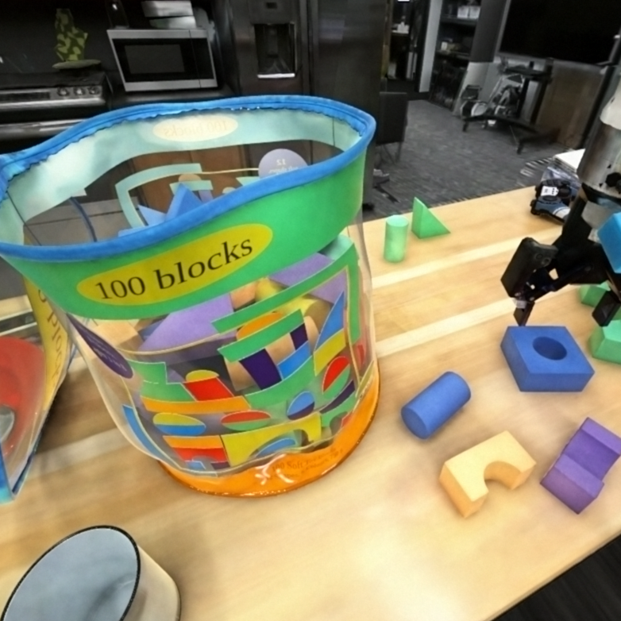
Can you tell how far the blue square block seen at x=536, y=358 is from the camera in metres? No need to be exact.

0.43 m

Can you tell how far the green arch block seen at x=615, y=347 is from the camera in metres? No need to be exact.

0.46 m

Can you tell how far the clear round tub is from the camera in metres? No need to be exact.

0.22 m

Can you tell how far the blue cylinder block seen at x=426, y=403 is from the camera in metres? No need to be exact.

0.38 m

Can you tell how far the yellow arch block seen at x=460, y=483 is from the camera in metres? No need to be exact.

0.32 m

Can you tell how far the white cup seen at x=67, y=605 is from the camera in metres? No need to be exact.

0.26 m

